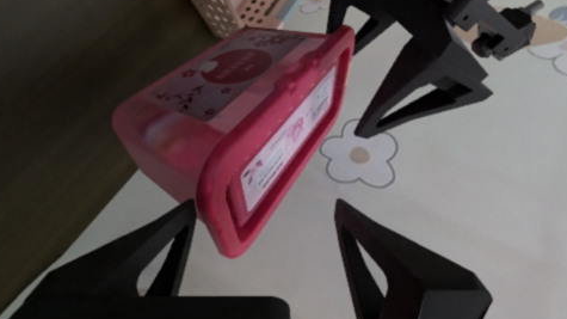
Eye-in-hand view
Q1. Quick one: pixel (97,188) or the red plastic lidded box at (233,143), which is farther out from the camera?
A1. pixel (97,188)

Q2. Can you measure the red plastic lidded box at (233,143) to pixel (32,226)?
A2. 0.306 m

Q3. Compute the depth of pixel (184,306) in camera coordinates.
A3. 0.067 m

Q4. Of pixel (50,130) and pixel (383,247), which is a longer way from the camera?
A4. pixel (50,130)

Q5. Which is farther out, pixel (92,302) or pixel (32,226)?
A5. pixel (32,226)

